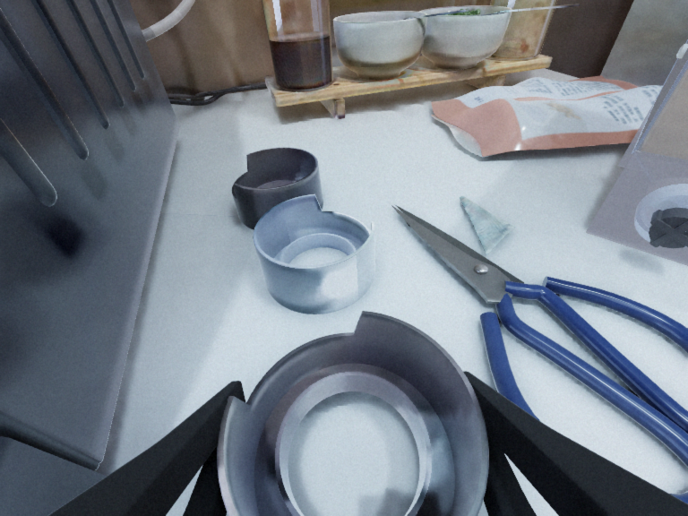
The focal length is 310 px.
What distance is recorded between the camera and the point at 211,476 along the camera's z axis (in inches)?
3.40

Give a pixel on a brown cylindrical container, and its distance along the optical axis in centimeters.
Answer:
(306,42), 34.7 centimeters

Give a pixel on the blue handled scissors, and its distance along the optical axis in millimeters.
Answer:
[664, 408], 128 millimeters

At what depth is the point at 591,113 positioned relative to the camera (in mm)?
313

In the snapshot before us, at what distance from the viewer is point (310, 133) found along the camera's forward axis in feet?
1.261

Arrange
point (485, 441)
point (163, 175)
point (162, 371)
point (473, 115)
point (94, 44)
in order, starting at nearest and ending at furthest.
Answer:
1. point (485, 441)
2. point (162, 371)
3. point (94, 44)
4. point (163, 175)
5. point (473, 115)

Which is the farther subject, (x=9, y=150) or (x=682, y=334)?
(x=682, y=334)

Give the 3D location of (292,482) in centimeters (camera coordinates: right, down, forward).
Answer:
(-2.0, 8.7, 12.2)

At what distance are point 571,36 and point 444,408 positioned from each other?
830 millimetres

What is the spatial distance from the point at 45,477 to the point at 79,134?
14.0 cm

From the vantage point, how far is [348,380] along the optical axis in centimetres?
12.3

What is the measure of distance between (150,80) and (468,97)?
357 millimetres

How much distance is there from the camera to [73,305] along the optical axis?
0.389 ft

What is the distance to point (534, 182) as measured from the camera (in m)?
0.275

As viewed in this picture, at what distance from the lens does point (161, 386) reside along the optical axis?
0.153 m

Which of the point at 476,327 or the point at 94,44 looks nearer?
the point at 476,327

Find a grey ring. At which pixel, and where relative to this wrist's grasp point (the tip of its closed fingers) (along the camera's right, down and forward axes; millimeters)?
(414, 357), offset (24, -8, 9)

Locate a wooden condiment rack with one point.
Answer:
(436,75)

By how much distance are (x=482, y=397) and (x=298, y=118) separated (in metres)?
0.420

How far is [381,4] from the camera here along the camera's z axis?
0.508m

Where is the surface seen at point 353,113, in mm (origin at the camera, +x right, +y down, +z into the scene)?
(13, -198, 429)
